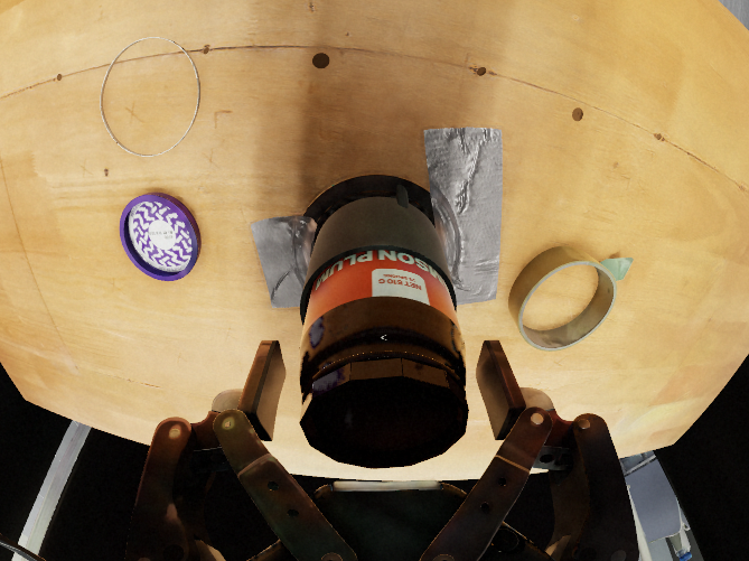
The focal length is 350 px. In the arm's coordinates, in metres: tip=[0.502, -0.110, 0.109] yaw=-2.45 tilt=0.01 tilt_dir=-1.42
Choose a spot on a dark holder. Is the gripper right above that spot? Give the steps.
Dark holder: at (365, 205)
Spot straight below the gripper: (376, 253)
Error right in the picture: about -0.006 m
Error up in the picture: about 0.038 m
Picture right, in the arm's axes = (cos(yaw), sin(yaw)) = (cos(-2.45), sin(-2.45)) = (-0.770, -0.638)
Picture up, in the arm's axes = (-sin(yaw), cos(yaw)) = (0.638, -0.770)
Move = error right * picture right + error up * picture up = -0.006 * (-0.770, -0.638) + 0.038 * (0.638, -0.770) = (0.029, -0.025) m
Goal = tip + move = (0.502, -0.110) + (0.029, -0.025) = (0.531, -0.135) m
Length of the move = sqrt(0.029^2 + (-0.025)^2) = 0.038 m
Lined up (within 0.02 m)? 0.038 >= 0.02, so no
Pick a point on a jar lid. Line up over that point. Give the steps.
Jar lid: at (169, 253)
Spot straight below the gripper: (376, 253)
Error right in the picture: about -0.150 m
Error up in the picture: about -0.001 m
Picture right, in the arm's axes = (cos(yaw), sin(yaw)) = (cos(-2.45), sin(-2.45)) = (-0.770, -0.638)
Picture up, in the arm's axes = (-sin(yaw), cos(yaw)) = (0.638, -0.770)
Move = error right * picture right + error up * picture up = -0.150 * (-0.770, -0.638) + (-0.001) * (0.638, -0.770) = (0.115, 0.096) m
Goal = tip + move = (0.502, -0.110) + (0.115, 0.096) = (0.617, -0.014) m
Length of the move = sqrt(0.115^2 + 0.096^2) = 0.150 m
Lined up before the move (within 0.02 m)? 0.150 >= 0.02, so no
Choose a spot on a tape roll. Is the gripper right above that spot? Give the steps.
Tape roll: at (558, 336)
Spot straight below the gripper: (376, 253)
Error right in the picture: about 0.150 m
Error up in the picture: about -0.070 m
Picture right, in the arm's axes = (cos(yaw), sin(yaw)) = (cos(-2.45), sin(-2.45)) = (-0.770, -0.638)
Picture up, in the arm's axes = (-sin(yaw), cos(yaw)) = (0.638, -0.770)
Move = error right * picture right + error up * picture up = 0.150 * (-0.770, -0.638) + (-0.070) * (0.638, -0.770) = (-0.160, -0.042) m
Goal = tip + move = (0.502, -0.110) + (-0.160, -0.042) = (0.342, -0.152) m
Length of the move = sqrt((-0.160)^2 + (-0.042)^2) = 0.165 m
Lined up (within 0.02 m)? 0.165 >= 0.02, so no
